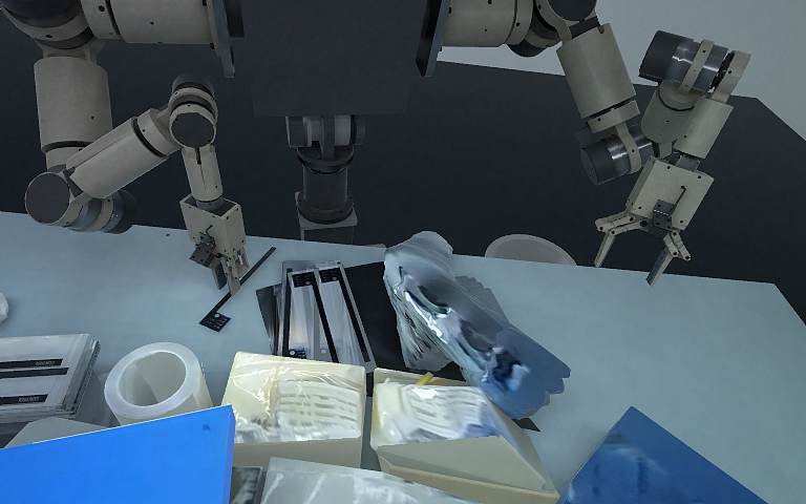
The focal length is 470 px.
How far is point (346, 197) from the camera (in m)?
1.161
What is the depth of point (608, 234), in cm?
73.4
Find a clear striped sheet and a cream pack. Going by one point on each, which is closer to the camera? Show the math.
Clear striped sheet: at (324, 291), depth: about 88.4 cm
Cream pack: at (488, 447), depth: about 60.0 cm
Comparison: 60.0 < 88.4
Closer to the camera: cream pack
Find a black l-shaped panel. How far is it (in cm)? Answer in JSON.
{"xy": [211, 321], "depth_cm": 82.7}
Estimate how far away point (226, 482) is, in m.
0.465
